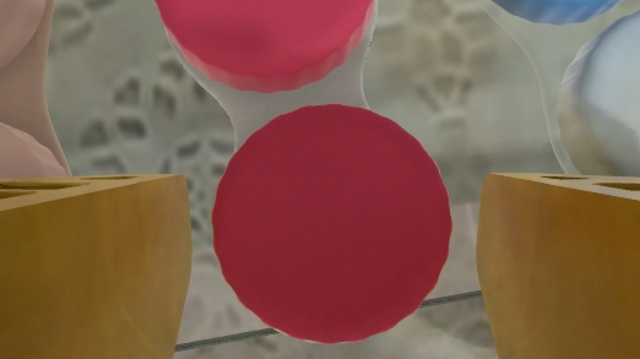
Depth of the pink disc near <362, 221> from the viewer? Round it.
8 cm
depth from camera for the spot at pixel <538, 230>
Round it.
7 cm
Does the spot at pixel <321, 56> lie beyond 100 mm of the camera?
nope
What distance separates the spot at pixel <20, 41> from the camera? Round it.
9 cm
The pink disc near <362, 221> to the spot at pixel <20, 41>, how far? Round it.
5 cm
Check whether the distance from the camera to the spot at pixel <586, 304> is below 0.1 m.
yep
